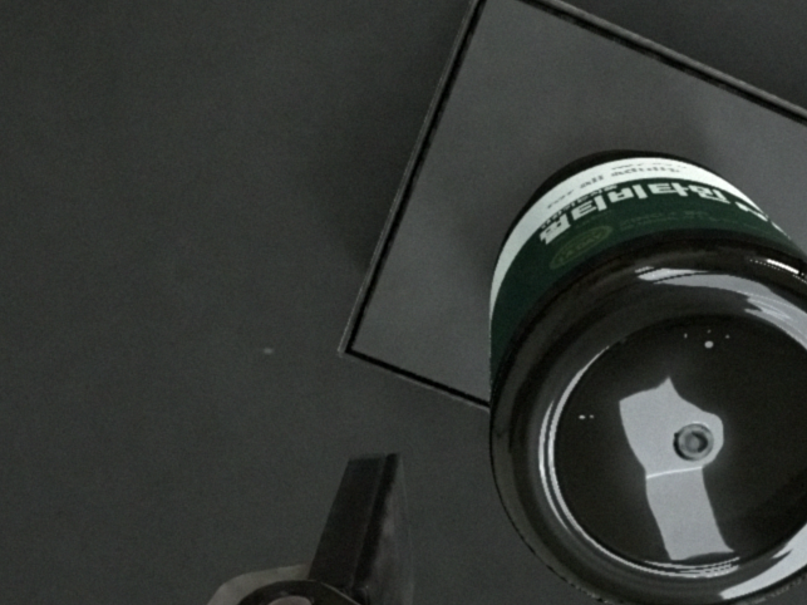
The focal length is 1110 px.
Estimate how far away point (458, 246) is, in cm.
27.6
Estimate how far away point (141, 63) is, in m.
0.333
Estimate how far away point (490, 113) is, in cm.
26.3
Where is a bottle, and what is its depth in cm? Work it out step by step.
Position in the image: (695, 437)
Edges: (524, 543), (803, 251)
Size in pixels = sqrt((803 - 524)^2 + (543 - 251)^2) = 404 px
Real size: about 6.1 cm
Distance = focal length * real size / size in pixels = 1110 * 6.1 / 404 = 16.8 cm
